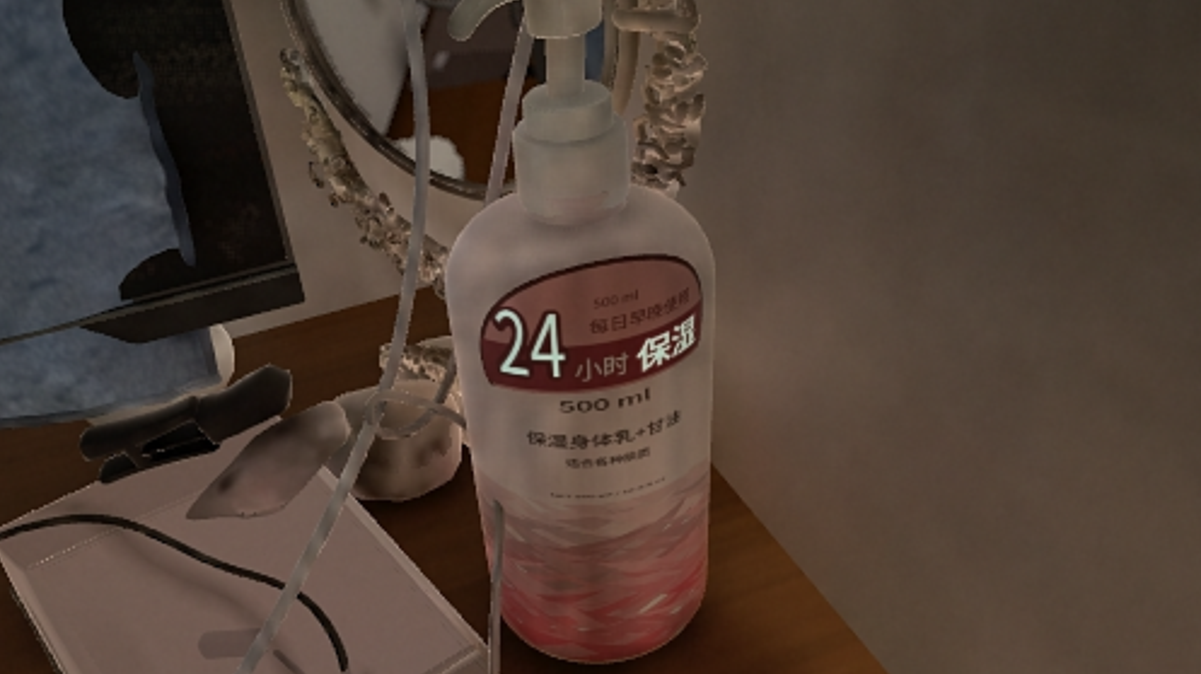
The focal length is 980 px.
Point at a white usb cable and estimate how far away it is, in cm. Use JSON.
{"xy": [499, 515], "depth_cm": 25.8}
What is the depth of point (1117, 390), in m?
0.18
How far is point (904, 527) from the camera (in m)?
0.26
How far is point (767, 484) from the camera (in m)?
0.33
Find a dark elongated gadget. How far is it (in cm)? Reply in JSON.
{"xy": [175, 428], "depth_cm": 31.5}
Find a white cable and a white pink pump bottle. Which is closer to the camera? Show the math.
White cable: at (412, 20), depth ~ 25.3 cm
White pink pump bottle: at (586, 312), depth ~ 21.2 cm
Comparison: 21.2 < 25.3
Answer: white pink pump bottle
